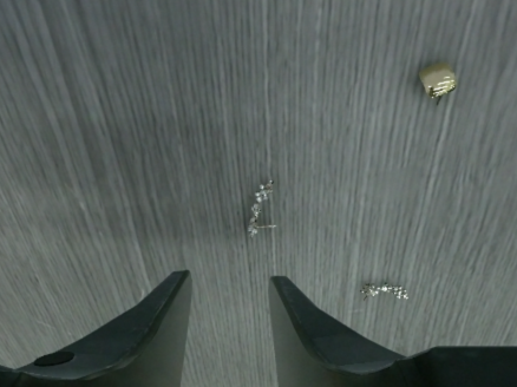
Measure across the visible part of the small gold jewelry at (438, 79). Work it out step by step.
Physical span ~ 1.2 cm
Edges: (432, 64), (445, 94)
Span in pixels = sqrt((445 - 432)**2 + (94 - 64)**2) = 33 px
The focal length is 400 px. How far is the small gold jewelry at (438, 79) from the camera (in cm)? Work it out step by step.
Depth = focal length * physical span / span in pixels = 400 * 1.2 / 33 = 14.5 cm
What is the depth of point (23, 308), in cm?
21.5
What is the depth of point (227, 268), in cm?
19.8
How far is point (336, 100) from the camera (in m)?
0.149
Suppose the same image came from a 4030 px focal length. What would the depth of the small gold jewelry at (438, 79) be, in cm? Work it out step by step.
Depth = focal length * physical span / span in pixels = 4030 * 1.2 / 33 = 146.5 cm
